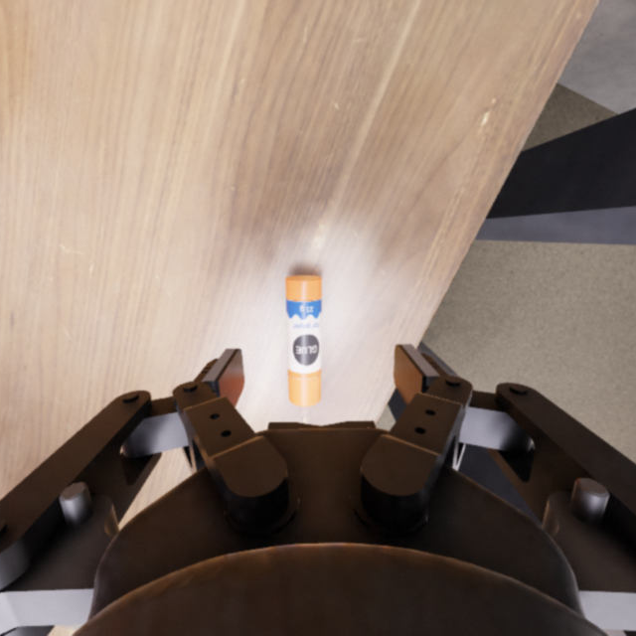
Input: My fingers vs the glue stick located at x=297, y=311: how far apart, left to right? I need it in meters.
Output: 0.014 left
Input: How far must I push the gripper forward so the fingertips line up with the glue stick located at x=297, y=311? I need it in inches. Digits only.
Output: 2.9
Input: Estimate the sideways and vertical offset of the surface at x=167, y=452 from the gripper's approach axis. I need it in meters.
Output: 0.142 left, 0.141 down
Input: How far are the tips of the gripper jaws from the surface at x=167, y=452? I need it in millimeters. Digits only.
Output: 223
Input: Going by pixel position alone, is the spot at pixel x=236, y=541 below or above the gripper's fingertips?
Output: below
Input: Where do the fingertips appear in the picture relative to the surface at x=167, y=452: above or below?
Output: above
